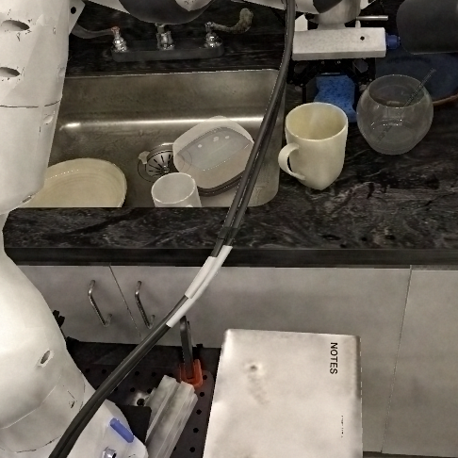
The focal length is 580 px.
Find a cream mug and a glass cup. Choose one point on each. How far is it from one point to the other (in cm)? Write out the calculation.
Cream mug: pixel (318, 154), depth ≈ 83.8 cm
Glass cup: pixel (393, 120), depth ≈ 87.4 cm
Offset across the image ≈ 13.1 cm
Depth offset = 87.4 − 83.8 = 3.6 cm
Distance = √(offset across the image² + depth offset²) = √(13.1² + 3.6²) = 13.6 cm
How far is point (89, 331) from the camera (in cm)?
107.2
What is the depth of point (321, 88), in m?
1.05
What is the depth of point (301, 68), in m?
1.15
